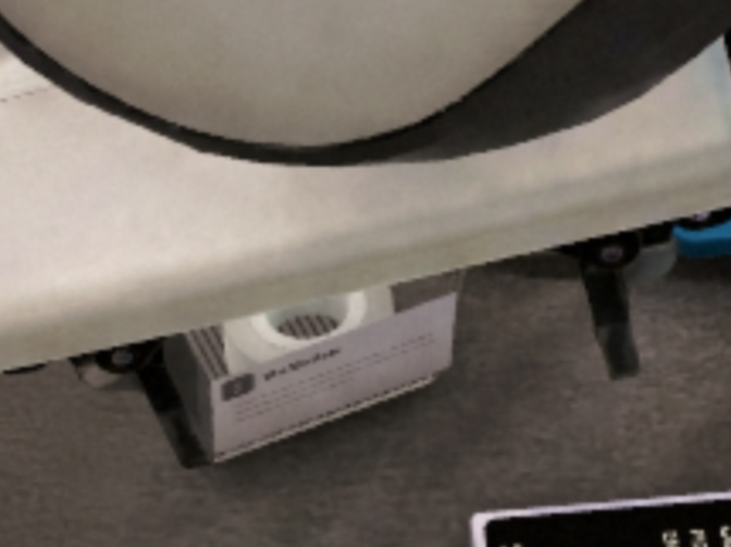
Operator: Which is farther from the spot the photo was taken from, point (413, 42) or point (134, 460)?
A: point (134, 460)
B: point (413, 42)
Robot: A: point (134, 460)
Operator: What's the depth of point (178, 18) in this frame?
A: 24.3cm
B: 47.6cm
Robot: A: 24.3cm
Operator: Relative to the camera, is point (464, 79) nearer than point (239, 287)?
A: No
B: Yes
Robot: B: Yes
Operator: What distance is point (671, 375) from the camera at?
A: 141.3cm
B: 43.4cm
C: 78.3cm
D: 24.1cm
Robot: C: 78.3cm
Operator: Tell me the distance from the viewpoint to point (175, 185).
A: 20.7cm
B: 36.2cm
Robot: B: 36.2cm
